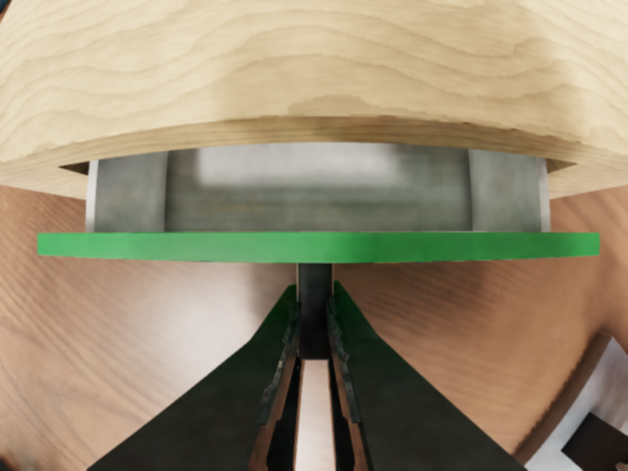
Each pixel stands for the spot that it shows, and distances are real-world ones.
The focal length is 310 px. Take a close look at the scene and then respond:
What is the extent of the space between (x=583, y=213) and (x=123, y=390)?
0.27 meters

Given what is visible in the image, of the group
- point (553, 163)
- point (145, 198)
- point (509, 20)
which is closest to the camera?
point (509, 20)

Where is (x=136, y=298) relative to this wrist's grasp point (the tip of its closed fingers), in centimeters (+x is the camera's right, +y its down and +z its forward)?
(-8.6, 1.0, 3.0)

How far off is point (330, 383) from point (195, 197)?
8.5 cm

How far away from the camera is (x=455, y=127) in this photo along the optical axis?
0.158 ft

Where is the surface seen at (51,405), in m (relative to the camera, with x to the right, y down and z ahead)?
(-0.174, 0.113, 0.130)

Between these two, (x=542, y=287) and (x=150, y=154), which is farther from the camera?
(x=542, y=287)

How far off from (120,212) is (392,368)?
0.09 meters

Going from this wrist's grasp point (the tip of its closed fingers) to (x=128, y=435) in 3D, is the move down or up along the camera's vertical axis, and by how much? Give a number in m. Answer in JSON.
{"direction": "down", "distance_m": 0.094}

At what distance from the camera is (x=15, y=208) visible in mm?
133

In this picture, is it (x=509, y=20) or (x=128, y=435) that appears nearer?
(x=509, y=20)

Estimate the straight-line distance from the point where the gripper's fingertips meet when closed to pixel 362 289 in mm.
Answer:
33

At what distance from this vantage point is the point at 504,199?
8.8 centimetres

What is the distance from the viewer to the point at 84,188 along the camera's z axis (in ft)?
0.32

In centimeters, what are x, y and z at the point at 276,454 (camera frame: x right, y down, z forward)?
(-1.0, 5.9, 6.9)

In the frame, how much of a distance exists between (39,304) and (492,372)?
253 mm

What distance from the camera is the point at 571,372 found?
0.400 ft

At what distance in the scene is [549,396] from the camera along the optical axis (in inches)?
4.81

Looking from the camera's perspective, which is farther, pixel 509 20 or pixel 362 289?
pixel 362 289

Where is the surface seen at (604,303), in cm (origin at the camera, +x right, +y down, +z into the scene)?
(17.1, 4.0, 12.2)

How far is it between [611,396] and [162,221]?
0.856ft

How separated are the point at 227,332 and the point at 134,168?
78 mm

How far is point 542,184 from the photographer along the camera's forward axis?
69 mm

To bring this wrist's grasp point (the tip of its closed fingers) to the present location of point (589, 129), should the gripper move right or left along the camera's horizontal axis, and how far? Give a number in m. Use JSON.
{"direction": "right", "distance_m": 0.058}

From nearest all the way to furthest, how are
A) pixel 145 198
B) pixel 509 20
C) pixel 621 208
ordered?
pixel 509 20 → pixel 145 198 → pixel 621 208

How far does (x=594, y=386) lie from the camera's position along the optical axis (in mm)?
107

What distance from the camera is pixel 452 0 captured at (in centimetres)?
4.6
